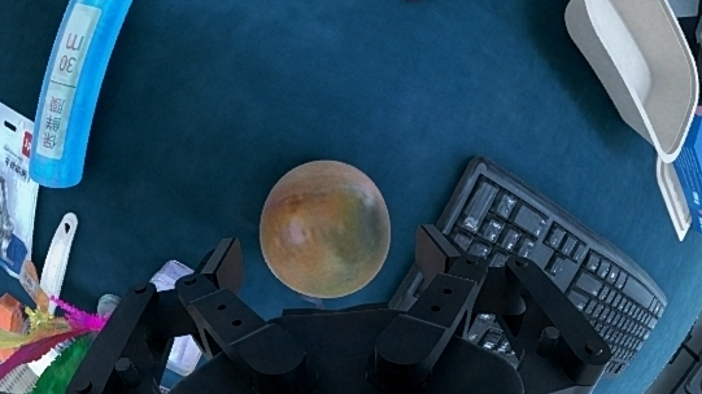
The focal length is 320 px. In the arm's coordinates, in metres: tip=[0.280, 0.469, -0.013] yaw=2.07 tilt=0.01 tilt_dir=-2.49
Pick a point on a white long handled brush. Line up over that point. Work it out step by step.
White long handled brush: pixel (59, 257)
Where the gripper would land: (325, 209)
Error right in the image ≈ -0.231 m
Error up in the image ≈ -0.023 m
Image right, in the arm's axes = (cos(yaw), sin(yaw)) = (cos(2.07), sin(2.07)) = (-0.479, 0.878)
Image up, in the arm's axes = (-sin(yaw), cos(yaw)) = (-0.878, -0.479)
Move = error right * image right + error up * image up = -0.231 * (-0.479, 0.878) + (-0.023) * (-0.878, -0.479) = (0.131, -0.192) m
New position = tip + move = (0.280, 0.469) + (0.131, -0.192) = (0.411, 0.277) m
Distance to move = sqrt(0.131^2 + (-0.192)^2) = 0.232 m
Lined up to begin with (within 0.02 m)? 0.232 >= 0.02, so no
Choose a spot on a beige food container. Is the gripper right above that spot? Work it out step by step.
Beige food container: pixel (613, 18)
Where the gripper would land: (325, 209)
Error right in the image ≈ 0.268 m
Error up in the image ≈ 0.163 m
Image right, in the arm's axes = (cos(yaw), sin(yaw)) = (cos(2.07), sin(2.07)) = (-0.479, 0.878)
Image up, in the arm's axes = (-sin(yaw), cos(yaw)) = (-0.878, -0.479)
Move = error right * image right + error up * image up = 0.268 * (-0.479, 0.878) + 0.163 * (-0.878, -0.479) = (-0.271, 0.157) m
New position = tip + move = (0.280, 0.469) + (-0.271, 0.157) = (0.009, 0.626) m
Distance to move = sqrt((-0.271)^2 + 0.157^2) = 0.313 m
Lined up (within 0.02 m)? 0.313 >= 0.02, so no
